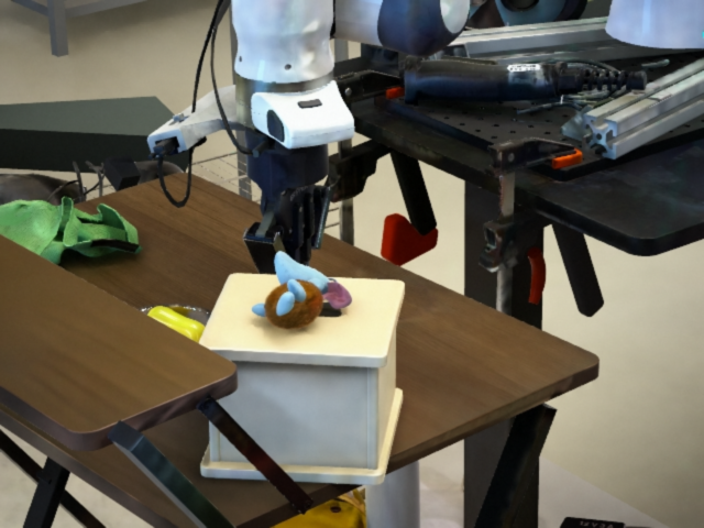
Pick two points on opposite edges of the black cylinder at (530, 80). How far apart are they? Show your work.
Real size ≈ 26.1 cm
Edge pixels: (399, 80), (646, 80)
Size in pixels = 646 − 399 = 247 px
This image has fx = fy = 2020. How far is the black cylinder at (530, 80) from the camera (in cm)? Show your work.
Distance from the camera = focal length × real size / size in pixels = 2020 × 26.1 / 247 = 213.4 cm
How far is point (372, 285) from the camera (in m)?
1.674
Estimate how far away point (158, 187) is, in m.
2.179
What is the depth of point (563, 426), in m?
3.123
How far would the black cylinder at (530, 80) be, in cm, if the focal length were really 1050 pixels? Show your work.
Distance from the camera = focal length × real size / size in pixels = 1050 × 26.1 / 247 = 111.0 cm
